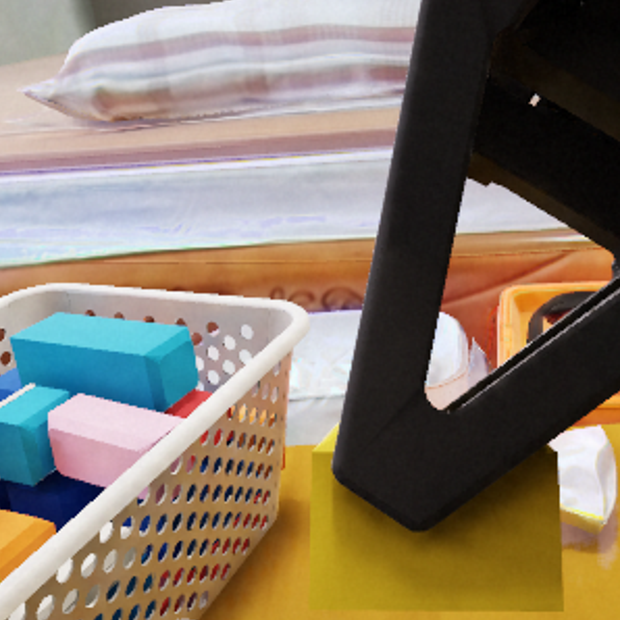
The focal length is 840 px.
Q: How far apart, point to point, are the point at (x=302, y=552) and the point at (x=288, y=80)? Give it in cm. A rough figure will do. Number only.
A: 68
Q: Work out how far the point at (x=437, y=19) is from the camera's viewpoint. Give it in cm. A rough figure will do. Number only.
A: 10
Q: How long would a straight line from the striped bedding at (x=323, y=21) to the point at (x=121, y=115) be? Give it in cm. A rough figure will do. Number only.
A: 27
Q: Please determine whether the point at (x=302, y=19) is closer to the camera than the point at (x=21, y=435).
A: Nope
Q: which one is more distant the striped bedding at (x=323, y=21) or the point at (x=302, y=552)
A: striped bedding at (x=323, y=21)
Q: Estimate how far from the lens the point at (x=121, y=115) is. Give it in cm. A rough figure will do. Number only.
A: 103
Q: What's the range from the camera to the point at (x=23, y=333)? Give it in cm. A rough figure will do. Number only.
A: 43
